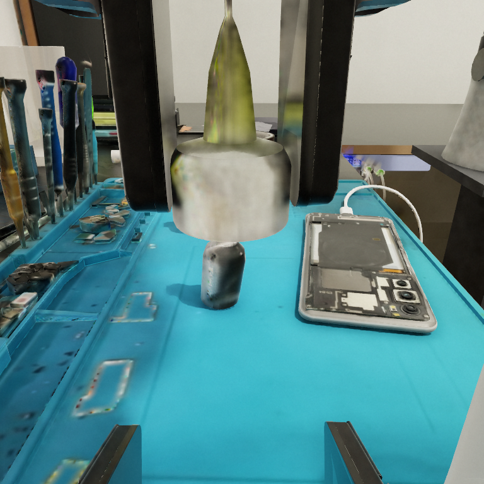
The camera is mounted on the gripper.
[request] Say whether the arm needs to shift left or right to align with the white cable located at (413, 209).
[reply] Right
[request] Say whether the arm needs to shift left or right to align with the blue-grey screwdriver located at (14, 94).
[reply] Left
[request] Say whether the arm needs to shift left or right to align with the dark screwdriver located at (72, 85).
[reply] Left
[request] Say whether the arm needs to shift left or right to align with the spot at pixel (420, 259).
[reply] Right
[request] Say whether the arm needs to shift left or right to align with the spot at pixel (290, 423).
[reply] Right
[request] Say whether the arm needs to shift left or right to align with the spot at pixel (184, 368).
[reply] Left
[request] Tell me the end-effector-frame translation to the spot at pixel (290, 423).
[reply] Right by 22 mm, then down by 15 mm, then forward by 52 mm
